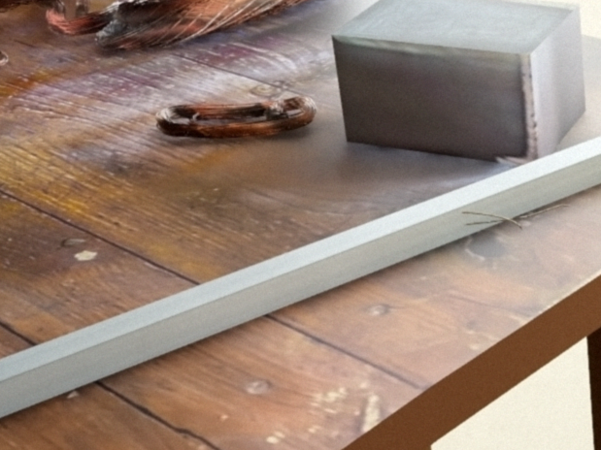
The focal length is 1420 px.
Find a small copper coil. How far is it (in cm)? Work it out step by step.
Pixel: (191, 129)
Edges: (156, 125), (316, 112)
Apparent size = √((316 − 156)² + (125 − 112)²) = 161 px
Actual size ≈ 10.3 cm
Depth = focal length × actual size / apparent size = 1420 × 10.3 / 161 = 90.8 cm
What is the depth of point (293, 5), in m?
1.092
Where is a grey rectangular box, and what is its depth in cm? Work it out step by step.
Pixel: (497, 67)
Edges: (336, 67), (584, 87)
Apparent size = √((584 − 336)² + (87 − 67)²) = 249 px
Actual size ≈ 15.1 cm
Depth = focal length × actual size / apparent size = 1420 × 15.1 / 249 = 86.1 cm
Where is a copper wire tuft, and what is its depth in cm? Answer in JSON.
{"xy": [190, 18], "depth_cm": 104.5}
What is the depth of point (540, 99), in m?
0.809
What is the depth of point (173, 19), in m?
1.043
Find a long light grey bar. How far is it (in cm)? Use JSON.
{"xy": [105, 355], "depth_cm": 65.5}
